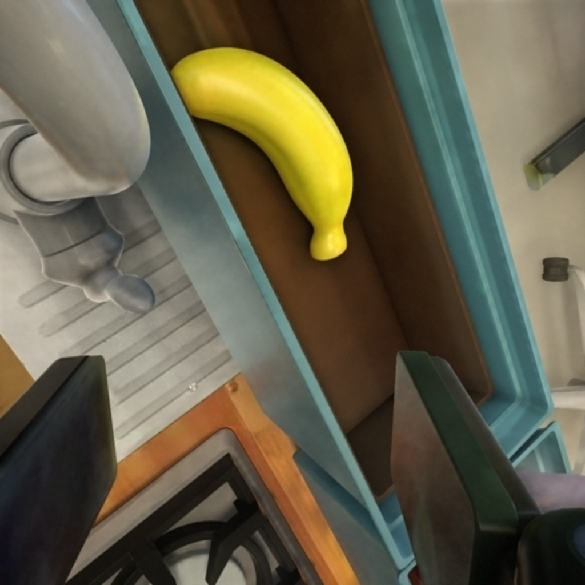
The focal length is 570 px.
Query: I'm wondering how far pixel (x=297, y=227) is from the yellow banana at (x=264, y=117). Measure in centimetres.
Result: 5.8
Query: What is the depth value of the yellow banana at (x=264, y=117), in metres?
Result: 0.195
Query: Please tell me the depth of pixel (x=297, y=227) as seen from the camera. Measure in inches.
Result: 9.5
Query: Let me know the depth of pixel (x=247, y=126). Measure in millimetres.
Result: 201
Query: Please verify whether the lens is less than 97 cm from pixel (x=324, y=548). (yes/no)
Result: yes
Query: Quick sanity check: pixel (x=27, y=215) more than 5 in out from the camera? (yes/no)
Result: yes
